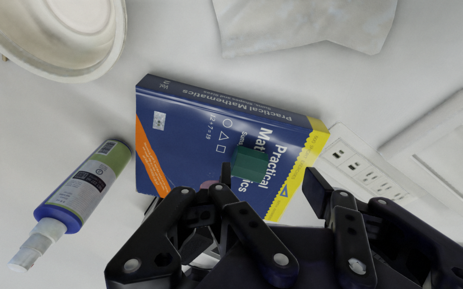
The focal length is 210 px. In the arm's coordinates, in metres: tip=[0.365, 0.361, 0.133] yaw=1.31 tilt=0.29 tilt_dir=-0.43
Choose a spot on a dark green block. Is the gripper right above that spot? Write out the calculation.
Dark green block: pixel (246, 159)
Where the gripper would land: (260, 110)
Offset right in the picture ≈ -0.012 m
Offset up in the picture ≈ -0.041 m
Picture right, in the arm's axes = (cos(yaw), sin(yaw)) = (cos(1.31), sin(1.31)) = (0.258, 0.966)
Picture up, in the arm's axes = (-sin(yaw), cos(yaw)) = (-0.966, 0.258)
Move = offset right · picture right + offset up · picture up = -0.012 · (0.258, 0.966) + (-0.041) · (-0.966, 0.258) = (0.037, -0.022) m
New position = tip + move = (0.365, 0.361) + (0.037, -0.022) = (0.402, 0.339) m
Length of the move = √(0.037² + (-0.022)²) = 0.043 m
Lined up (within 0.02 m)? 0.043 ≥ 0.02, so no
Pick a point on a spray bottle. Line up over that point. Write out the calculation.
Spray bottle: pixel (81, 185)
Where the gripper would land: (260, 110)
Offset right in the picture ≈ -0.208 m
Offset up in the picture ≈ -0.085 m
Picture right, in the arm's axes = (cos(yaw), sin(yaw)) = (cos(1.31), sin(1.31)) = (0.258, 0.966)
Picture up, in the arm's axes = (-sin(yaw), cos(yaw)) = (-0.966, 0.258)
Move = offset right · picture right + offset up · picture up = -0.208 · (0.258, 0.966) + (-0.085) · (-0.966, 0.258) = (0.028, -0.223) m
New position = tip + move = (0.365, 0.361) + (0.028, -0.223) = (0.393, 0.138) m
Length of the move = √(0.028² + (-0.223)²) = 0.225 m
Lined up before moving (within 0.02 m)? 0.225 ≥ 0.02, so no
